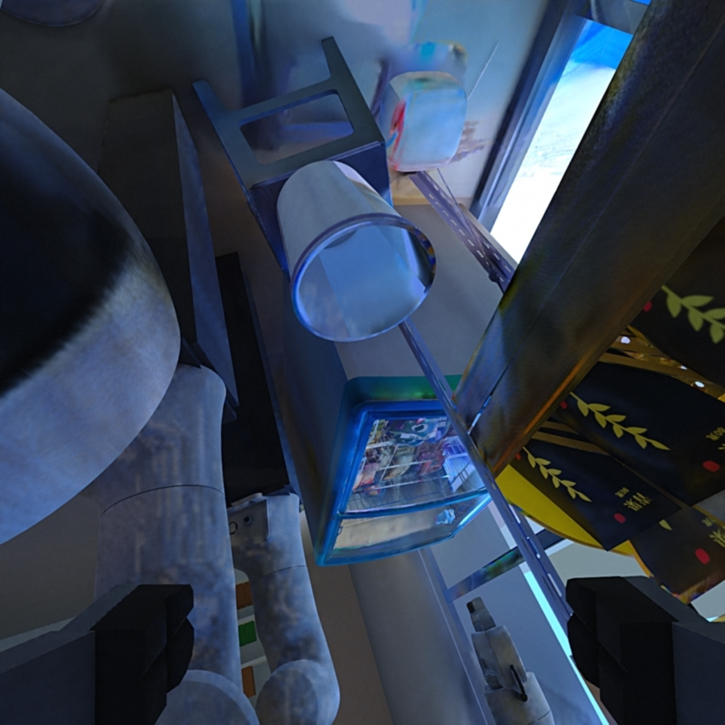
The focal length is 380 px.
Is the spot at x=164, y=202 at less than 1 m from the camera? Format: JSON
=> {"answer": true}
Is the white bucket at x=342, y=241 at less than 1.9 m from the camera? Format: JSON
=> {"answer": true}
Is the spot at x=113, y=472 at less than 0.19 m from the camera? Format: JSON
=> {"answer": false}
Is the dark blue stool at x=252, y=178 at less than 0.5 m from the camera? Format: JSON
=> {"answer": false}
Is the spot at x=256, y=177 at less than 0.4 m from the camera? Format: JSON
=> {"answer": false}
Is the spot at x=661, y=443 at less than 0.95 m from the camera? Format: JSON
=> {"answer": true}
